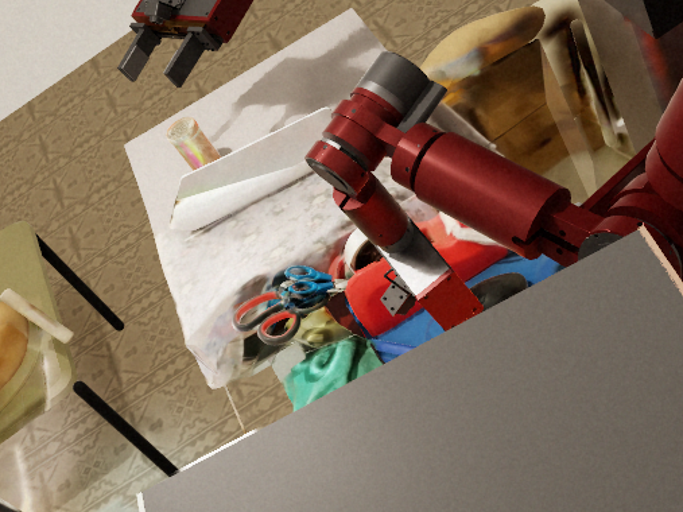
estimated depth of point (442,492): 503 mm
estimated depth of the flat white panel at (228,179): 1406 mm
estimated depth of point (625,26): 1141 mm
